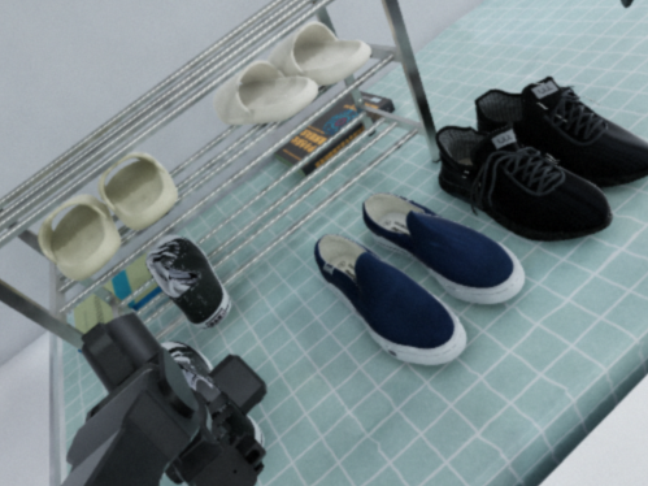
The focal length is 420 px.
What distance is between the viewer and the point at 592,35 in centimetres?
85.1

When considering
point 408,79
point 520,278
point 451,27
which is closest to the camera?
point 520,278

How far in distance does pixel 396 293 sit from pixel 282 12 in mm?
450

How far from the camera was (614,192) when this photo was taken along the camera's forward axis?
1.952 feet

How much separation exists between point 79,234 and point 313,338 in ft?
1.360

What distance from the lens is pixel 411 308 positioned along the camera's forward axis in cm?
53.3

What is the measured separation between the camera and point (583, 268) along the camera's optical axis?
0.540m

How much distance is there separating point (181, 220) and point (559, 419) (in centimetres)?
52.2

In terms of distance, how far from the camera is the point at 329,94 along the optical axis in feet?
3.473

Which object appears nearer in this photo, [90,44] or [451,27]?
[90,44]

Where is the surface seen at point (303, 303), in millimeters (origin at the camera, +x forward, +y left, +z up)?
(691, 35, -99)

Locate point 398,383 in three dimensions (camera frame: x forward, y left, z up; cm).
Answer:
(53.4, -9.2, -17.6)

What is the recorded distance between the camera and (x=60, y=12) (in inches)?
28.81

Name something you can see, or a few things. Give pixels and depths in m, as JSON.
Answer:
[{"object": "black sneaker", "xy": [546, 208], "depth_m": 0.567}, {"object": "navy blue shoe", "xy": [490, 272], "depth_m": 0.536}]

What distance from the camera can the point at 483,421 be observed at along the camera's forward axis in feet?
1.530

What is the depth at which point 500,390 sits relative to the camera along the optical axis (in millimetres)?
481

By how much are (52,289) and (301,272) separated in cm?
39.1

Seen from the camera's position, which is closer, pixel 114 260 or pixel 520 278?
pixel 520 278
